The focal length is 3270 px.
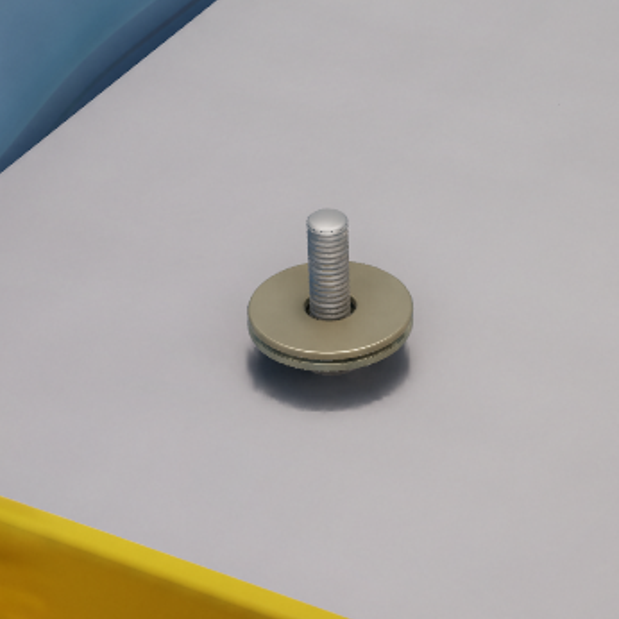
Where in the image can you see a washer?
[326,340]

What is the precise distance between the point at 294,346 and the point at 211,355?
0.027 meters

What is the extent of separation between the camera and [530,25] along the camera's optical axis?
0.750 m

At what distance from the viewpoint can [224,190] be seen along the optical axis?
2.285ft

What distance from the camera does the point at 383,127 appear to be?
0.715 meters

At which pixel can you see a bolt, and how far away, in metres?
[331,260], 0.627 metres

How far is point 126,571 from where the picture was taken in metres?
0.501

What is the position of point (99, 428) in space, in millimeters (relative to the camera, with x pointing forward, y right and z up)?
(628, -40, -23)

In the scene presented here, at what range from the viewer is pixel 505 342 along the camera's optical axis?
2.123ft

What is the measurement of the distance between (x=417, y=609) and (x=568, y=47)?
200 mm

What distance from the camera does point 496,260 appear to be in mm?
671

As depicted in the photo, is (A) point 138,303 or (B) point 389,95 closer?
(A) point 138,303

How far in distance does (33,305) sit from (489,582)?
0.417 feet

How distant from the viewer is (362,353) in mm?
625

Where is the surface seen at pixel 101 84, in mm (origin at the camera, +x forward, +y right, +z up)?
(763, -49, 52)

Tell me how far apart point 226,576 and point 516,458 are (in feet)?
0.430

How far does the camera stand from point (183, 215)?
0.689 m

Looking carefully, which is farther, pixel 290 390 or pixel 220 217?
pixel 220 217
